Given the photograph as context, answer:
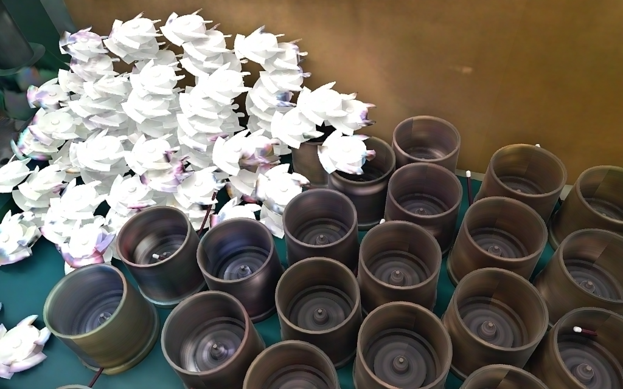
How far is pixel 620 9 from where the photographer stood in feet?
1.029

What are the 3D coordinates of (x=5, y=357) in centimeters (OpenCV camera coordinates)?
(-23.4, 12.4, 34.6)

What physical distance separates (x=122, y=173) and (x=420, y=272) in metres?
0.291

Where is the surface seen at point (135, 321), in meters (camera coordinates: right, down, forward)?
(-0.127, 0.091, 0.327)

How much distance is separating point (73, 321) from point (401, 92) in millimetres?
341

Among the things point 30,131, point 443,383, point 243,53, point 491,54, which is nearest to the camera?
point 443,383

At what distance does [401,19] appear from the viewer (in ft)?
1.305

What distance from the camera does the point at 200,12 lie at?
17.76 inches

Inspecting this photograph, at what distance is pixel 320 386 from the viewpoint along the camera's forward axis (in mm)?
305

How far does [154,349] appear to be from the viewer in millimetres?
350

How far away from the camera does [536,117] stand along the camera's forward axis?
1.284 ft

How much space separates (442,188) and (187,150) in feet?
0.800

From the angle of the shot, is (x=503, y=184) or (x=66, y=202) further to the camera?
(x=66, y=202)

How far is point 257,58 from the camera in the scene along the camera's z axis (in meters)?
0.406

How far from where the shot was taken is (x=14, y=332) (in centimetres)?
35.9

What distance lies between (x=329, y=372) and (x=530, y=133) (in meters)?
0.273

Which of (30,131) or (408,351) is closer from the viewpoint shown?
(408,351)
